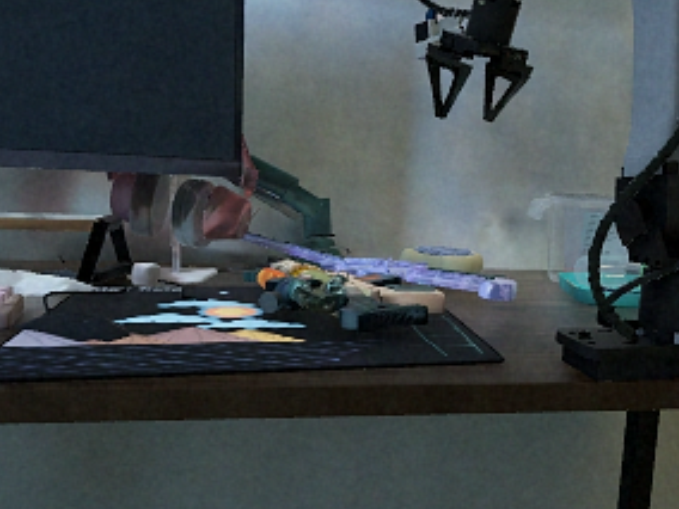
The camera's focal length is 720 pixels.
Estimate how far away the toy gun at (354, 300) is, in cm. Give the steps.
Real size ≈ 19.4 cm
Opposite edges: (260, 286), (442, 314)
Size in the image = √((442 - 260)² + (314 - 286)²) = 184 px
Distance from the camera = focal length · real size / size in the image = 720 · 19.4 / 184 = 75.9 cm
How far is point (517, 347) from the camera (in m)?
0.684
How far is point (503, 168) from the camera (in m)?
1.203
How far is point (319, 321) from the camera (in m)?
0.739
